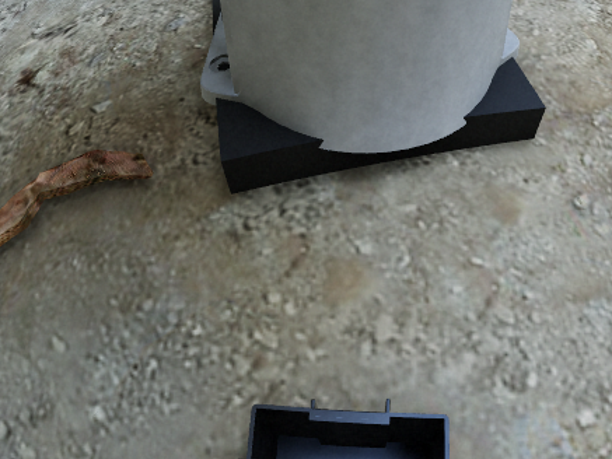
<question>how far away is the reddish-brown crumpled scrap at pixel (x=79, y=168) from the camera in this shot
[mm]</question>
<answer>279mm</answer>
<question>Is the surface at (x=261, y=416) less than 300mm out from the lens?</question>
<answer>yes</answer>
<question>Depth to the surface at (x=482, y=30), please. [mm]</question>
<answer>228mm</answer>
